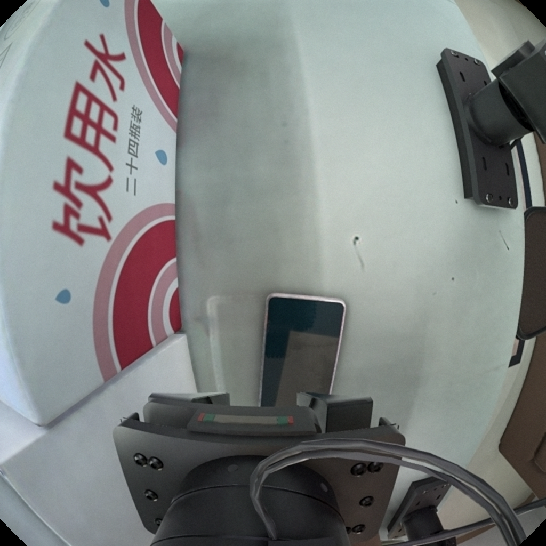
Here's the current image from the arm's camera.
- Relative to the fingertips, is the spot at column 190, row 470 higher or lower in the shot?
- lower
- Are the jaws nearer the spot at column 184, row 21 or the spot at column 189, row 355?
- the spot at column 189, row 355
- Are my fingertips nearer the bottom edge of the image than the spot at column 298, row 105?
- yes
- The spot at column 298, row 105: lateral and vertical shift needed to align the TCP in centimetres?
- 3.2 cm to the right; 26.4 cm up
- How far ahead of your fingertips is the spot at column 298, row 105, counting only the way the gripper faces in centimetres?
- 3.6 cm
